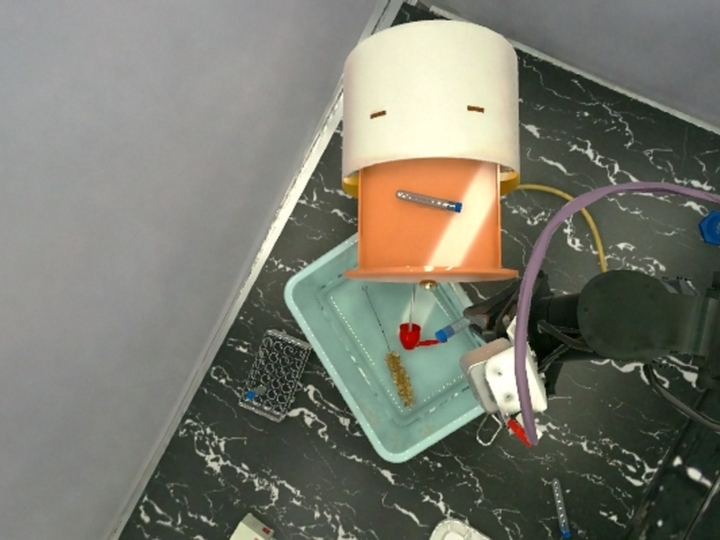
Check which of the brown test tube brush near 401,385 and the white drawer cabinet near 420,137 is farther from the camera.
The brown test tube brush.
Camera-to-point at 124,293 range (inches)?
22.3 inches.
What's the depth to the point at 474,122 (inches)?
21.6 inches.
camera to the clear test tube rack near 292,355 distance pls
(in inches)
30.6 inches.
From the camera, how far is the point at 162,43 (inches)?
17.2 inches.
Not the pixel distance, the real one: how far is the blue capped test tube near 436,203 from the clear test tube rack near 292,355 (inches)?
14.0 inches.
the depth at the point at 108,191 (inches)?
18.3 inches.
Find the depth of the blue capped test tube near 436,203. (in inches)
23.2 inches.
